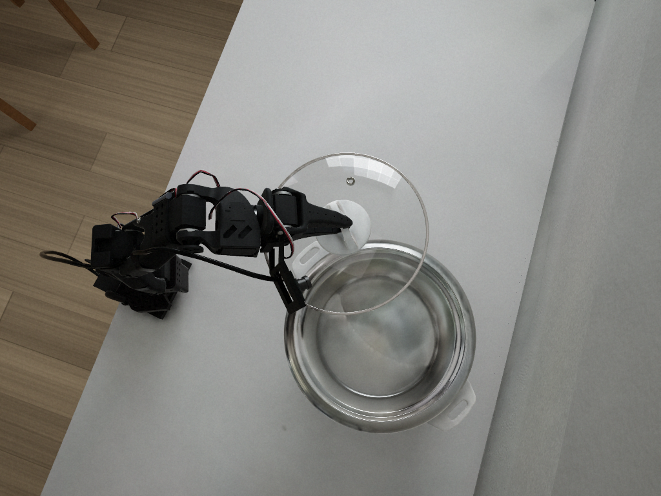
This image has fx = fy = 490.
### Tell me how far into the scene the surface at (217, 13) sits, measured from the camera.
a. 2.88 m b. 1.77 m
b.

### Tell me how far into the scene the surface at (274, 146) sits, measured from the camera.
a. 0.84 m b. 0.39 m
a.

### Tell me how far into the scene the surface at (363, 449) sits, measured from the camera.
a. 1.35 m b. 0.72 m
b.

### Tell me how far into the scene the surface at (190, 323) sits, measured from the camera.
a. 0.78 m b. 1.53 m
a.

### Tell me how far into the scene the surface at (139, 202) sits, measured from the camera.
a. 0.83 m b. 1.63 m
b.

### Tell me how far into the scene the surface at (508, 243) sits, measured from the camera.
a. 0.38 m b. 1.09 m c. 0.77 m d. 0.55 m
c.

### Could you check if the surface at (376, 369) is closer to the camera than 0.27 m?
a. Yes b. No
b.

